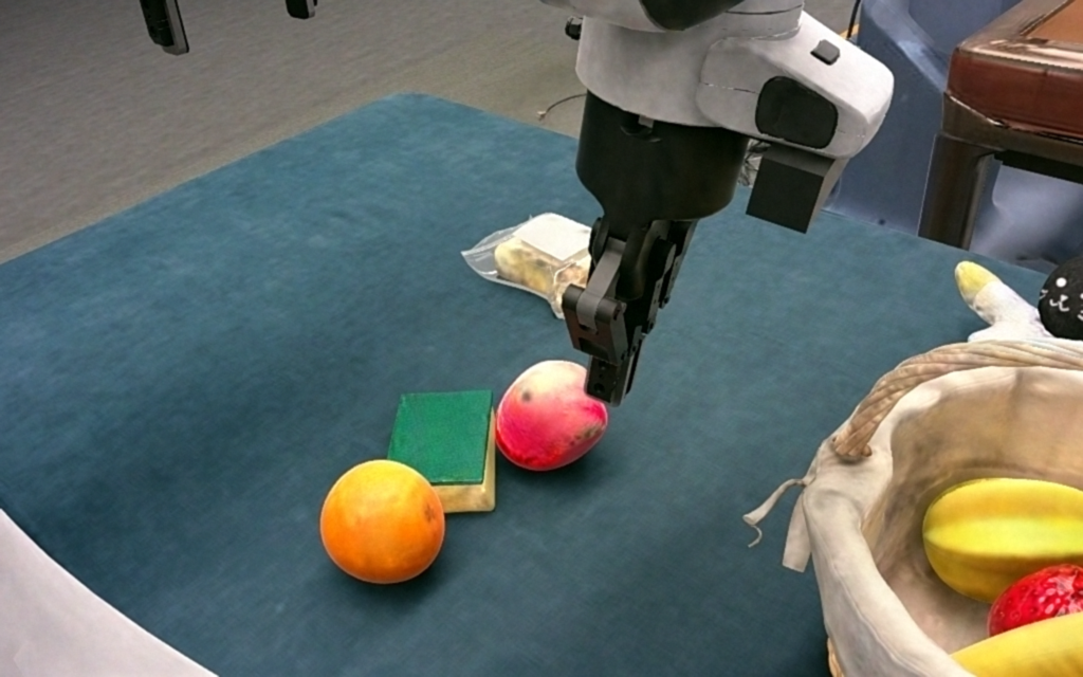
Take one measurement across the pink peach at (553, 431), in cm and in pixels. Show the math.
Real size ≈ 7.0 cm
Endpoints: (524, 372), (569, 463)
Apparent size = √((569 − 524)² + (463 − 372)²) = 102 px
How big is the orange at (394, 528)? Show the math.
Real size ≈ 7.5 cm
Endpoints: (328, 495), (438, 550)
Apparent size = √((438 − 328)² + (550 − 495)²) = 123 px
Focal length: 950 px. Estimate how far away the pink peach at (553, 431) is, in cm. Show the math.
Depth = focal length × real size / apparent size = 950 × 7.0 / 102 = 65.2 cm
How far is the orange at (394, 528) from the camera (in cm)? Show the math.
Depth = focal length × real size / apparent size = 950 × 7.5 / 123 = 57.9 cm
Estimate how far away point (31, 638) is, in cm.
8.1
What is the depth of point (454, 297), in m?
0.860
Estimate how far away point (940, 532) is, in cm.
50.4
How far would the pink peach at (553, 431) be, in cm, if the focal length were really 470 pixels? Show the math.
Depth = focal length × real size / apparent size = 470 × 7.0 / 102 = 32.3 cm
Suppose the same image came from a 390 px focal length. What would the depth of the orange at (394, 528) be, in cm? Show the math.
Depth = focal length × real size / apparent size = 390 × 7.5 / 123 = 23.8 cm
